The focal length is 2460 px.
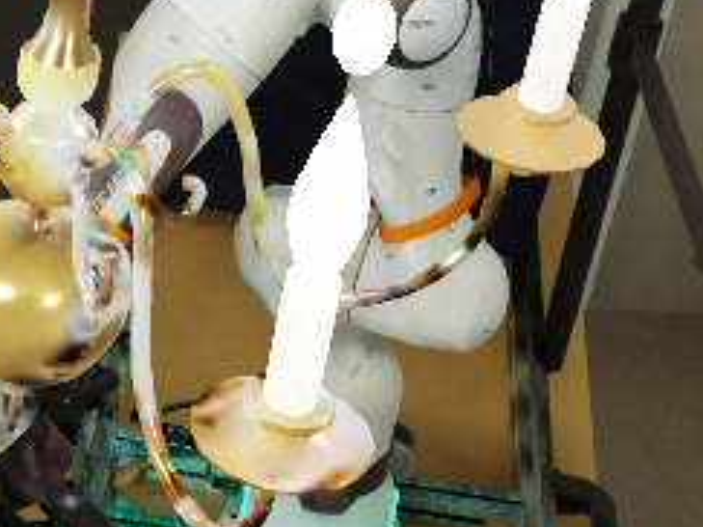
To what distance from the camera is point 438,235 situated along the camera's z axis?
7.203 ft

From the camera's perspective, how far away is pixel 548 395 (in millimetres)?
2769

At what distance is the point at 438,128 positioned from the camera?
214.5cm

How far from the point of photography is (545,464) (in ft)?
8.74

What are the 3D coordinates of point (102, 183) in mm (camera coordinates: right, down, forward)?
(-193, -62, 1907)

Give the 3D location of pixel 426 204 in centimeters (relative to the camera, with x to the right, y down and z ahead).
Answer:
(6.6, -5.2, 218.1)

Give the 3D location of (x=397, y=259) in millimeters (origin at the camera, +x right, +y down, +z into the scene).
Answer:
(41, -4, 2203)

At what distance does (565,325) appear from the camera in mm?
2833

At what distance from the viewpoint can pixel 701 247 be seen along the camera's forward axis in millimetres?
2301

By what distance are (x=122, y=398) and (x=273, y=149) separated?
15.19 inches

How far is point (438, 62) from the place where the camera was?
2048 millimetres

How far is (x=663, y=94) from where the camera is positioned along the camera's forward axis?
254.0 cm

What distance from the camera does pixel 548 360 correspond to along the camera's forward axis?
112.56 inches

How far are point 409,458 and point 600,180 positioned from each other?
0.41m

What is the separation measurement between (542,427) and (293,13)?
0.87 meters
